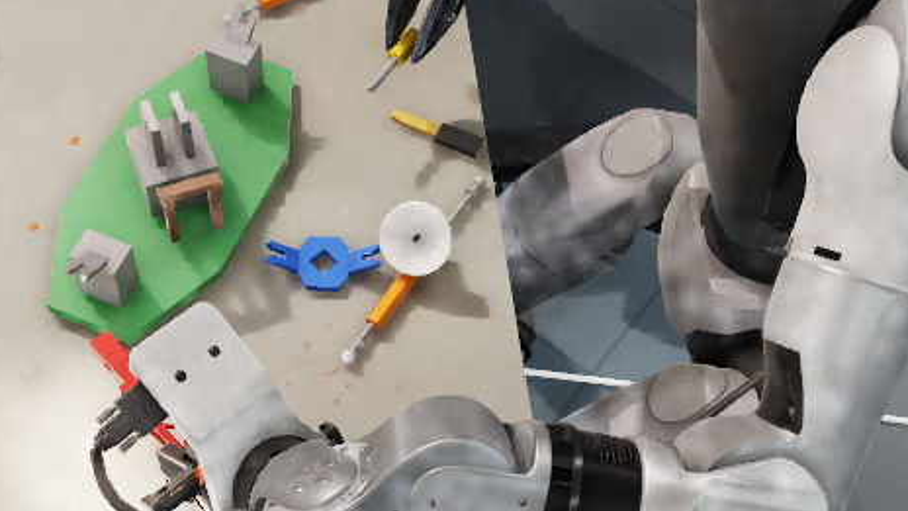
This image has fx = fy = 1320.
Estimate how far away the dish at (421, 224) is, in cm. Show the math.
Physical span: about 4.7 cm
Edges: (416, 201), (416, 275)
Span in the image = 275 - 201 = 74 px
Distance = focal length * physical span / span in the image = 1320 * 4.7 / 74 = 83.8 cm
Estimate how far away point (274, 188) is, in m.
0.871
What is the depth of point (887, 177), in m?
0.560
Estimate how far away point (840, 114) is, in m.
0.575
